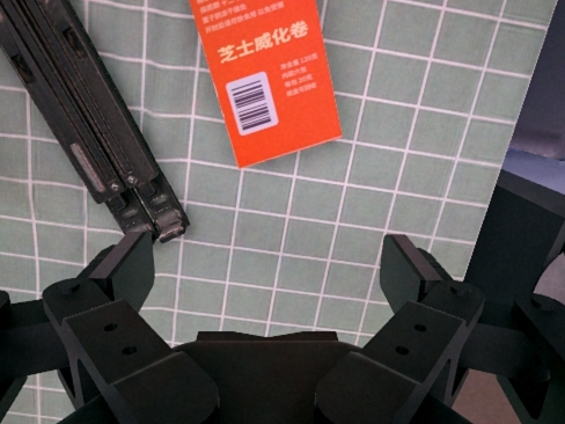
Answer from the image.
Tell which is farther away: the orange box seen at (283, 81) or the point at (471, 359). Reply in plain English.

The orange box seen at (283, 81), by depth.

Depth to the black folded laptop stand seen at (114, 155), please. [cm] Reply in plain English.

Around 33.2 cm.

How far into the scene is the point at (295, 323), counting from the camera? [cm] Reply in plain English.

About 40.7 cm.

